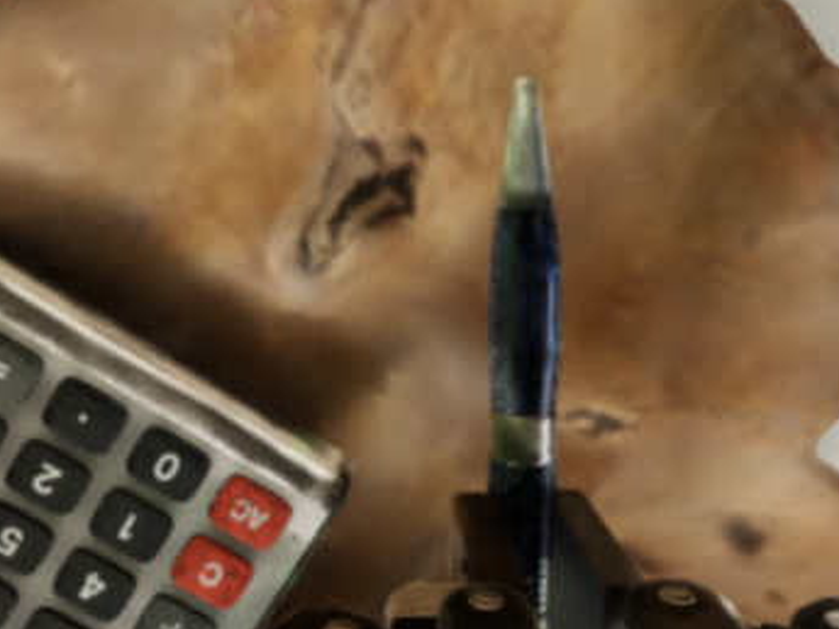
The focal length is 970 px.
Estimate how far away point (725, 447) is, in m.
0.184
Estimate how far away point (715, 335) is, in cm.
18.5
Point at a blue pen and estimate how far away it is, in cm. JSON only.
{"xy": [523, 481], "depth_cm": 15.3}
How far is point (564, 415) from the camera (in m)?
0.195
